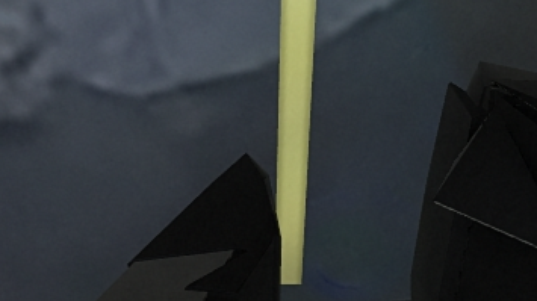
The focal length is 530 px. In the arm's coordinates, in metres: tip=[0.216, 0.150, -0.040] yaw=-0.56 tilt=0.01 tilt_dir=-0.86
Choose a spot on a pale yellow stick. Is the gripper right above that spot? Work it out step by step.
Pale yellow stick: pixel (291, 83)
Going straight down, the gripper lands at: (317, 151)
Error right in the picture ≈ -0.005 m
Error up in the picture ≈ 0.014 m
Picture right, in the arm's axes = (cos(yaw), sin(yaw)) = (cos(-0.56), sin(-0.56)) = (0.847, -0.531)
Picture up, in the arm's axes = (-sin(yaw), cos(yaw)) = (0.531, 0.847)
Move = error right · picture right + error up · picture up = -0.005 · (0.847, -0.531) + 0.014 · (0.531, 0.847) = (0.003, 0.015) m
Goal = tip + move = (0.216, 0.150) + (0.003, 0.015) = (0.219, 0.165) m
Length of the move = √(0.003² + 0.015²) = 0.015 m
Lined up (within 0.02 m)? 0.015 < 0.02, so yes
